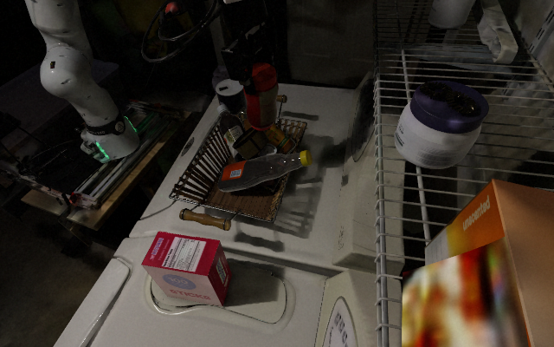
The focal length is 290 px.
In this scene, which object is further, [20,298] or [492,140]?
[20,298]

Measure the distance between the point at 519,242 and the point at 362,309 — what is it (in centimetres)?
32.8

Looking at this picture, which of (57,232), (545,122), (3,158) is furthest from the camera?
(57,232)

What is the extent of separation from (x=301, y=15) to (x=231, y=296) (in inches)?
77.31

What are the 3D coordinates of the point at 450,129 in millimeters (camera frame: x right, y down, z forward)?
(208, -52, 353)

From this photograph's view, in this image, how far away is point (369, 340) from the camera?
425mm

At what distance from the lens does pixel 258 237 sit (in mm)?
703

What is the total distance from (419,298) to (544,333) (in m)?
0.09

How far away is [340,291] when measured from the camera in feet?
1.79

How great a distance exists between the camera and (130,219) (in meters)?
1.61

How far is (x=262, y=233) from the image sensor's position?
0.71 metres

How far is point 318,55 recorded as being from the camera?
2.20m

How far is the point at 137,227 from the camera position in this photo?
2.685 feet

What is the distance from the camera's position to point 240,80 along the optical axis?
1.670ft

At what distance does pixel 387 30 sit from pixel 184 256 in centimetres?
197.5

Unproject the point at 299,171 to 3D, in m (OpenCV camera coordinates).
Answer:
(0.062, -0.006, 0.830)

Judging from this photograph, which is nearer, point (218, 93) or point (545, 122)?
point (545, 122)

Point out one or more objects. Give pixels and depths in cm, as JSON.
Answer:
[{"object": "brown wicker basket", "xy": [247, 202], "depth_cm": 75.9}, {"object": "white jar", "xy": [411, 140], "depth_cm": 39.0}, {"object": "big clear bottle", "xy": [248, 179], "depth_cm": 70.0}]
